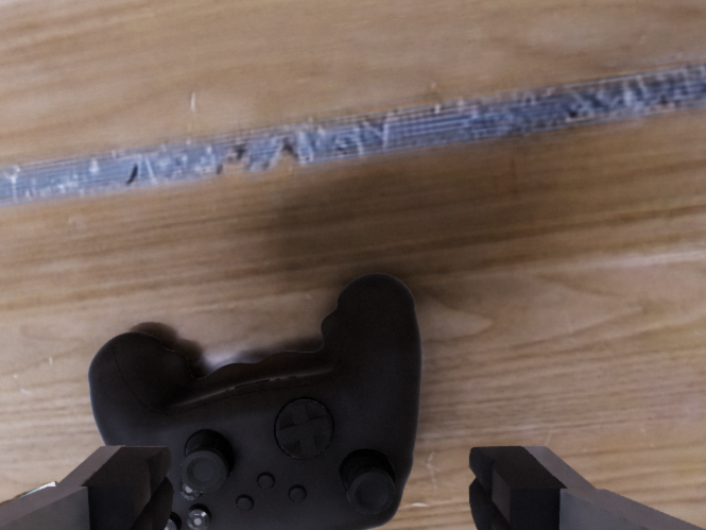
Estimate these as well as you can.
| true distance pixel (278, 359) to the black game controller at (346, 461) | 53mm. |
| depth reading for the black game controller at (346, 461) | 149mm. |
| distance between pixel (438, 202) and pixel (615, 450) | 152mm. |
